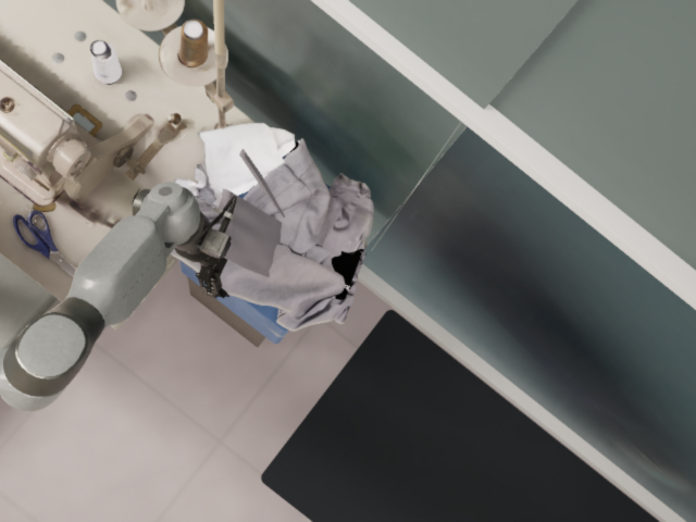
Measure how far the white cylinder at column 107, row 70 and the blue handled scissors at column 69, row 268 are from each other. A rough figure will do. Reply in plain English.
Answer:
The direct distance between the white cylinder at column 107, row 70 and the blue handled scissors at column 69, row 268 works out to 0.4 meters.
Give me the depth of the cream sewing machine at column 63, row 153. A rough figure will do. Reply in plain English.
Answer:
In camera coordinates, the cream sewing machine at column 63, row 153 has a depth of 1.5 meters.
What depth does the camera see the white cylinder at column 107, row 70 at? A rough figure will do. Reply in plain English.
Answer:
As far as I can tell, the white cylinder at column 107, row 70 is 1.7 meters from the camera.
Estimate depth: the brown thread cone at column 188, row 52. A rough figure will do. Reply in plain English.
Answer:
The range from the camera to the brown thread cone at column 188, row 52 is 1.6 meters.
